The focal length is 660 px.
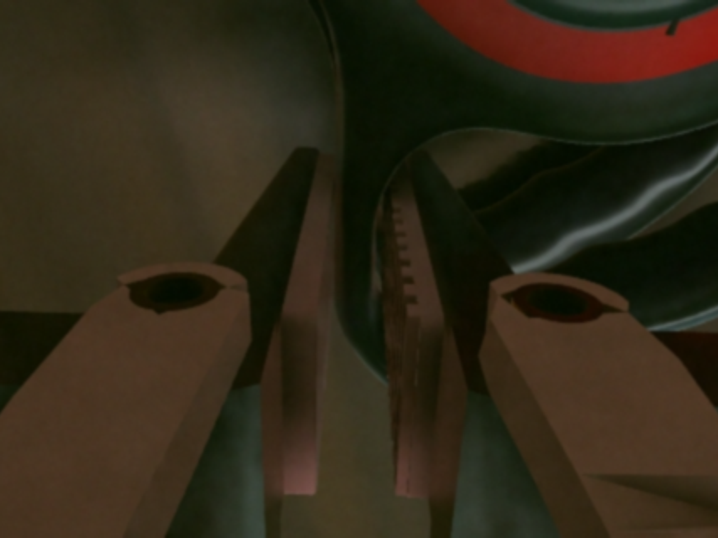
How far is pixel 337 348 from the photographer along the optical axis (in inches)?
8.62

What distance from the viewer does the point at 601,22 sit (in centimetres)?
7.1

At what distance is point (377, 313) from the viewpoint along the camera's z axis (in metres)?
0.11

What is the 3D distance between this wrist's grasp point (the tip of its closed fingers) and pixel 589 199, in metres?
0.07

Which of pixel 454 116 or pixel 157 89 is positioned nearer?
pixel 454 116

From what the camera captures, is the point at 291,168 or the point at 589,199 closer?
the point at 291,168

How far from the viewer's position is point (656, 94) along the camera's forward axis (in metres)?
0.08

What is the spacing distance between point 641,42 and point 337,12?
3.4 centimetres

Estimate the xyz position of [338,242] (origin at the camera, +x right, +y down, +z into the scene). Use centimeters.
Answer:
(-0.3, -0.4, 9.4)

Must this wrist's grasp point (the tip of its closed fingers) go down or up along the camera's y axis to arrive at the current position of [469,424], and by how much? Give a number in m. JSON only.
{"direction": "down", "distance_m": 0.019}

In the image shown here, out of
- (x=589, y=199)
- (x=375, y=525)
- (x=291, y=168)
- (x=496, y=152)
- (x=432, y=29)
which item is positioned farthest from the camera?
(x=375, y=525)

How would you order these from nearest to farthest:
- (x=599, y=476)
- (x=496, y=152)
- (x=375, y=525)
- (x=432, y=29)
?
(x=599, y=476) < (x=432, y=29) < (x=496, y=152) < (x=375, y=525)

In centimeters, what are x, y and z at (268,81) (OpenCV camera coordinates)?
(-2.3, -4.8, 16.7)

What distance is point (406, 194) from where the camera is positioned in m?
0.09

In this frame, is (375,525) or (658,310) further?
(375,525)

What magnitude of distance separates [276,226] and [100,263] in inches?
5.74

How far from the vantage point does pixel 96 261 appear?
0.20 m

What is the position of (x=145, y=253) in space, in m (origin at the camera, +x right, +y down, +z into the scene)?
(-0.064, -0.005, 0.197)

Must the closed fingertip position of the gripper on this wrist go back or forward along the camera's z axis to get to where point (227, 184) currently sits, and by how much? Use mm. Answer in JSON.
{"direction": "forward", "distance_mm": 76}

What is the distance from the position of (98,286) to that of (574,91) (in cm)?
16.9

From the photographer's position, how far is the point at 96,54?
0.16 meters

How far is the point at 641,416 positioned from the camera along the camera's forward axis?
0.03 metres

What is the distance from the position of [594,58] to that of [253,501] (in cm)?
5.9

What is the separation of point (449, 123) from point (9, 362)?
0.177 feet

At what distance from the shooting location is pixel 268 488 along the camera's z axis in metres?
0.05

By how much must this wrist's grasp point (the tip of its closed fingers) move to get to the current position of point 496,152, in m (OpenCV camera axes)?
(0.037, -0.023, 0.070)
